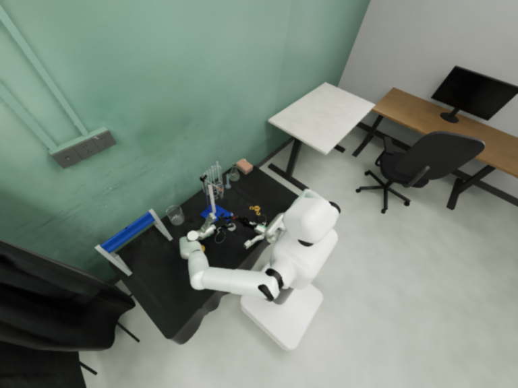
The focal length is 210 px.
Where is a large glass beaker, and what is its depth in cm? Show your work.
Location: (175, 215)
Edge pixels: (171, 206), (180, 224)
Apparent span = √((180 − 171)² + (224 − 206)²) = 20 px
Physical span ≈ 13.0 cm
Depth = focal length × physical span / apparent span = 210 × 13.0 / 20 = 136.5 cm
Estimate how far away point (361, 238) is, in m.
2.283
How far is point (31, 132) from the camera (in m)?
0.858
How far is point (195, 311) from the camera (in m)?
1.107
